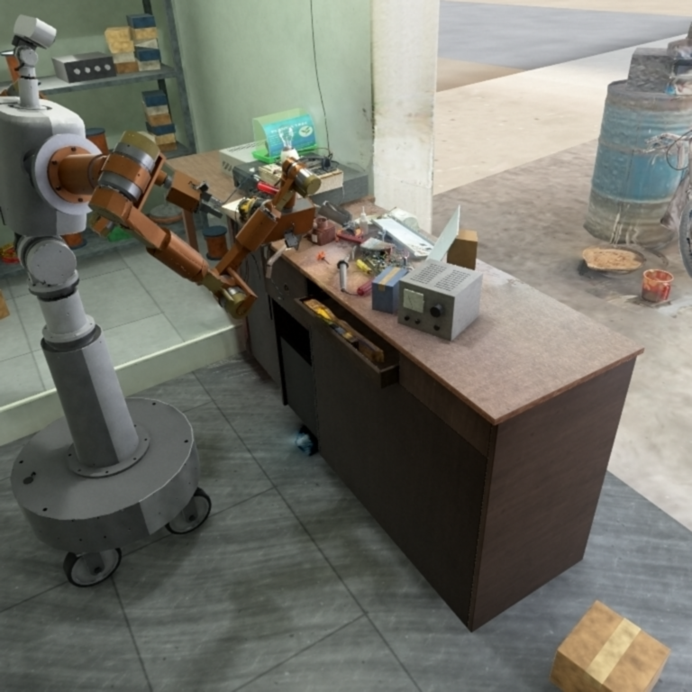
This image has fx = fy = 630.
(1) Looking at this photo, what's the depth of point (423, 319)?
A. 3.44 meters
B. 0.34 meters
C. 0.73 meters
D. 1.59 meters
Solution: D
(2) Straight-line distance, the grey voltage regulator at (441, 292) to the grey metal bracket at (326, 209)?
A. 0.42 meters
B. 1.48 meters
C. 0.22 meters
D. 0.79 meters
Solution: D
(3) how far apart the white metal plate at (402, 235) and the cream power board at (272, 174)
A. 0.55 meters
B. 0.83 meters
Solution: A
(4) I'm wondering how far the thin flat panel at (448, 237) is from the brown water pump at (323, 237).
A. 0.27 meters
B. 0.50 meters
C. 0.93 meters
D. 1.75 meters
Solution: B
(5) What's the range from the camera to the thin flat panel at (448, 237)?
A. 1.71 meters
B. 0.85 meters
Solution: A
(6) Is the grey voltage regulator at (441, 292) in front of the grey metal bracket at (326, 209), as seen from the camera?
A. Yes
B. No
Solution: A
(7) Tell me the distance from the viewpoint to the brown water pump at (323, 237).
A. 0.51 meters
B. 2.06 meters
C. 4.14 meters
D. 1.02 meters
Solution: B
